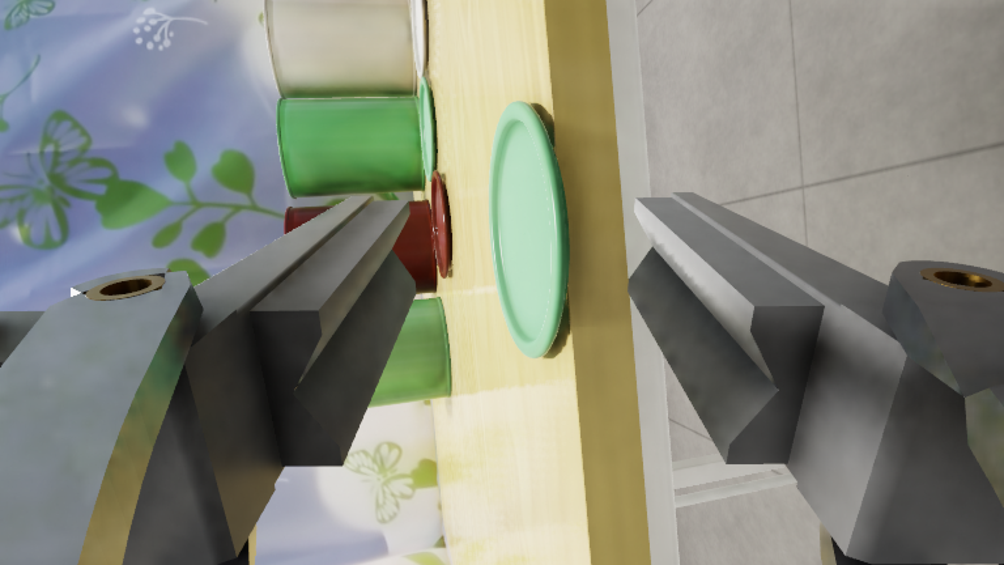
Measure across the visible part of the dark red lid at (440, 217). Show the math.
Actual size ~ 8.4 cm
Opposite edges: (437, 170), (446, 278)
Size in pixels = sqrt((446 - 437)**2 + (278 - 170)**2) = 108 px
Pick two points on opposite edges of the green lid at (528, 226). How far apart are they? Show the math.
Actual size ~ 8.2 cm
Opposite edges: (520, 100), (537, 358)
Size in pixels = sqrt((537 - 520)**2 + (358 - 100)**2) = 259 px
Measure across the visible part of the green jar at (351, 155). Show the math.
Actual size ~ 9.8 cm
Opposite edges: (348, 98), (353, 194)
Size in pixels = sqrt((353 - 348)**2 + (194 - 98)**2) = 96 px
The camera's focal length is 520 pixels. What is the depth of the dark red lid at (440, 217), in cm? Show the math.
Depth = focal length * actual size / size in pixels = 520 * 8.4 / 108 = 40.4 cm
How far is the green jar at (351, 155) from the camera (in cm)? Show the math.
Depth = focal length * actual size / size in pixels = 520 * 9.8 / 96 = 53.1 cm
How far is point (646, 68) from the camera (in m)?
1.496
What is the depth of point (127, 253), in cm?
65.2
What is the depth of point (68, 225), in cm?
64.2
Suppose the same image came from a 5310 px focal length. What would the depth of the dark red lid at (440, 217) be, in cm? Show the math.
Depth = focal length * actual size / size in pixels = 5310 * 8.4 / 108 = 413.0 cm
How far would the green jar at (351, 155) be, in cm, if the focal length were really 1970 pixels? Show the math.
Depth = focal length * actual size / size in pixels = 1970 * 9.8 / 96 = 201.1 cm
